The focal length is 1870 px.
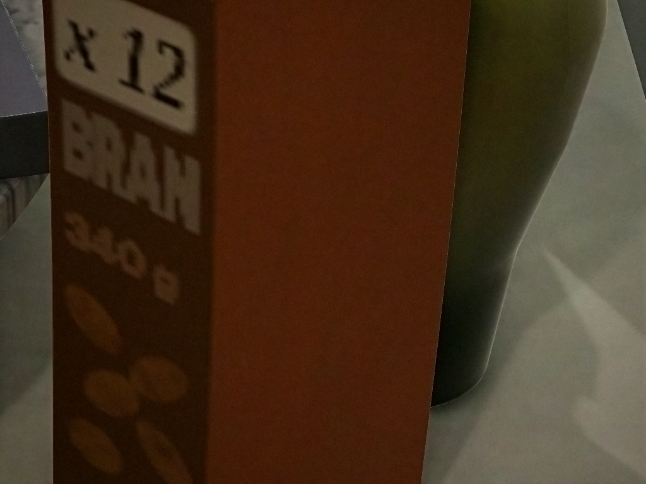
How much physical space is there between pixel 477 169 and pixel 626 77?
1.491 ft

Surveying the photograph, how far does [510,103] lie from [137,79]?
188 mm

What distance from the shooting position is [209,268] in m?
0.724

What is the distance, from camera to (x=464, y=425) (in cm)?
94.0

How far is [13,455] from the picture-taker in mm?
905

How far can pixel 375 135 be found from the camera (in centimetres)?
73.9

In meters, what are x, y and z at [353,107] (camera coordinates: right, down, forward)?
(0.012, -0.052, 0.726)

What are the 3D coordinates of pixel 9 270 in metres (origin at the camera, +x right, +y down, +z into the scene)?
(-0.175, 0.016, 1.037)

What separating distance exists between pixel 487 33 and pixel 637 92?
470 millimetres

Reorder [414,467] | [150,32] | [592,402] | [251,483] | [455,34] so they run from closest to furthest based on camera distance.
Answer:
1. [150,32]
2. [455,34]
3. [251,483]
4. [414,467]
5. [592,402]

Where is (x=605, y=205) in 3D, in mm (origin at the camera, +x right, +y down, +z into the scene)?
(171, -22, 1124)

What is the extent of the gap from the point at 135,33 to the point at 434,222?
16.0cm

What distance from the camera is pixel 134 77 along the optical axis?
70.9cm

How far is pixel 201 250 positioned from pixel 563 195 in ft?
1.486

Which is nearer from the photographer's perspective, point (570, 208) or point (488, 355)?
point (488, 355)

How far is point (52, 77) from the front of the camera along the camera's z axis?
738 mm

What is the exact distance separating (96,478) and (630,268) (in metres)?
0.380

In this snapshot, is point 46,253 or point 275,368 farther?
point 46,253

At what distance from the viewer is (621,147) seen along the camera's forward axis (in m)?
1.183

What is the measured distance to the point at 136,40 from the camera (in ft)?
2.295

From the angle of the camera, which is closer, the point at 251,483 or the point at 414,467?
the point at 251,483

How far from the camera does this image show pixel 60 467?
83.6cm

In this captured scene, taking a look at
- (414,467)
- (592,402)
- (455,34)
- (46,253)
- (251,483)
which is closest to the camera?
(455,34)
